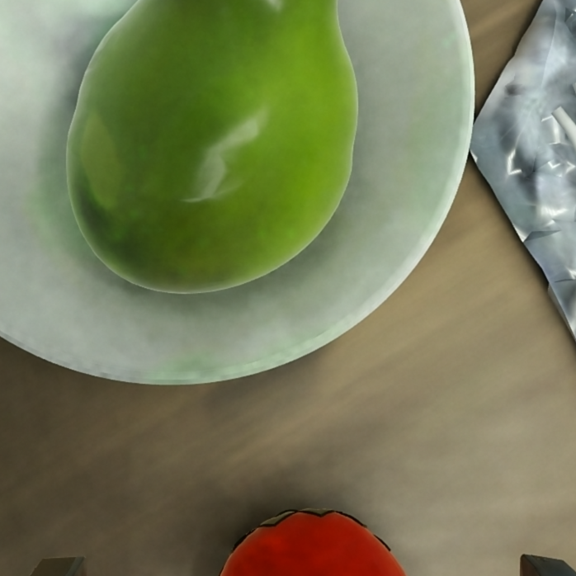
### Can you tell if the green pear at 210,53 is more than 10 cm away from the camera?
Yes.

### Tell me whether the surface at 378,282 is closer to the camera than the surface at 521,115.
Yes.

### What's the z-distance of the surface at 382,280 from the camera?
19.8 cm.

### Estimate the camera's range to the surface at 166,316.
21.2 cm.

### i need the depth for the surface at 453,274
25.7 cm.

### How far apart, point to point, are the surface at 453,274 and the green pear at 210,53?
10.1 cm.

